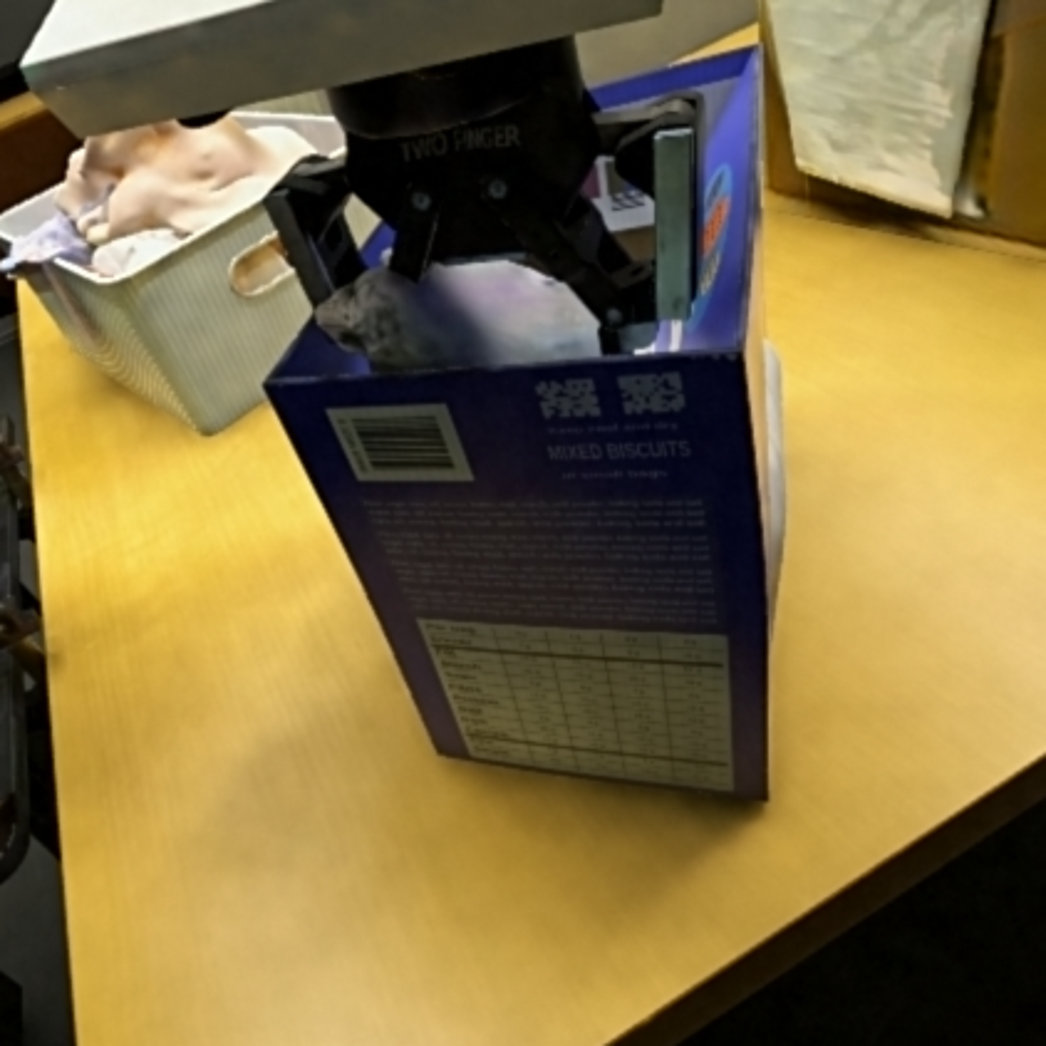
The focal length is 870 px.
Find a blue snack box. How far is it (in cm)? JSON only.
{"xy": [628, 571], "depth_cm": 30.6}
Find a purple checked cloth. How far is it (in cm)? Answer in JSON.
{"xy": [30, 254], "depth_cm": 77.5}
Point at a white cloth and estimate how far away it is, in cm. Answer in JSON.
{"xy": [903, 78], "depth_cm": 59.3}
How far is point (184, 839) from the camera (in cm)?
44.9
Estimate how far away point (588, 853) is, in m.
0.378
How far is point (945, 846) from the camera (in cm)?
35.5
